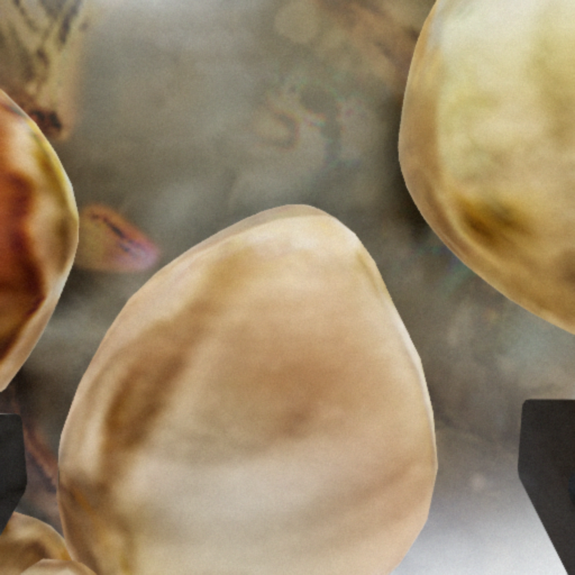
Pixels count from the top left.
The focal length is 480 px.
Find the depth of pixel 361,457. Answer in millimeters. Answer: The camera is 68 millimeters from pixel 361,457.
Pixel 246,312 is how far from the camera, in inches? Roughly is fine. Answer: Pixel 246,312 sits about 3 inches away.
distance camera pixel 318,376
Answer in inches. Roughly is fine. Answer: Pixel 318,376 sits about 3 inches away.
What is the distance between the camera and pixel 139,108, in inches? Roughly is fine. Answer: 5 inches from the camera.
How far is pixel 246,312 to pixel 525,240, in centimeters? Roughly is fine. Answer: Approximately 5 centimeters.
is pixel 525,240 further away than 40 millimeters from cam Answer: Yes.
